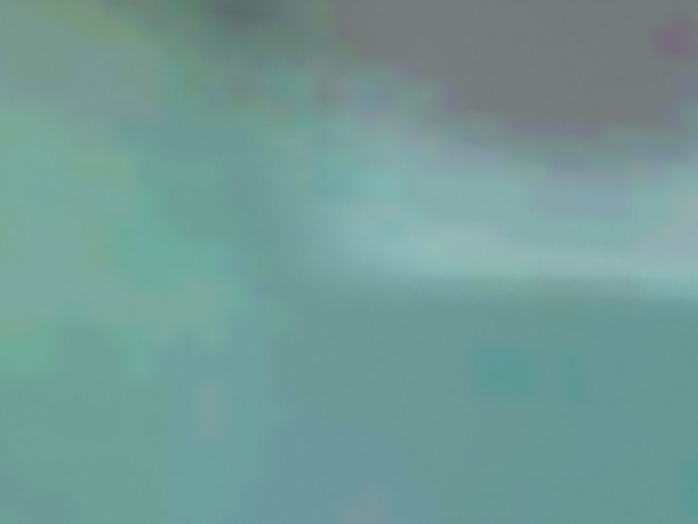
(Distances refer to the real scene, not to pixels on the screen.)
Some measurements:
The straight-line distance between point (586, 489) and point (73, 117) is 1.3 in.
The distance from the camera to point (288, 133) is 3.2 in.
Judging by eye, point (235, 202) is 3.1 in from the camera.
Along the camera's viewing axis, point (657, 39) is 3.5 in out.
Judging by eye, point (362, 484) is 3.0 in from the camera.
The distance from the camera to point (586, 489) is 3.1 in.
